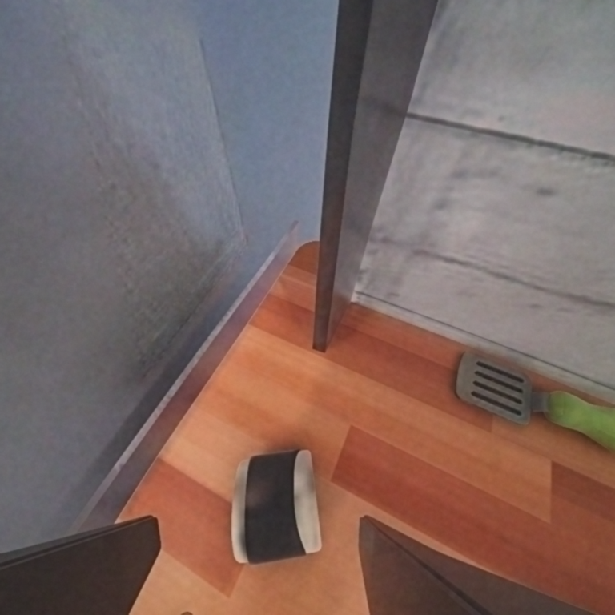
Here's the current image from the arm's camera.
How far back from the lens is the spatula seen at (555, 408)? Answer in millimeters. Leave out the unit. 143
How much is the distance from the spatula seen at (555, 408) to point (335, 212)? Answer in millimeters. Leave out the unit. 161
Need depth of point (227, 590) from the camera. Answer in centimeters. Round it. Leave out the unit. 12
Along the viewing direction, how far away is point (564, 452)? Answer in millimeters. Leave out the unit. 144
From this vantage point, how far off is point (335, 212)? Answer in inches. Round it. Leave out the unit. 3
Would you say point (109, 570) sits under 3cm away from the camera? No.
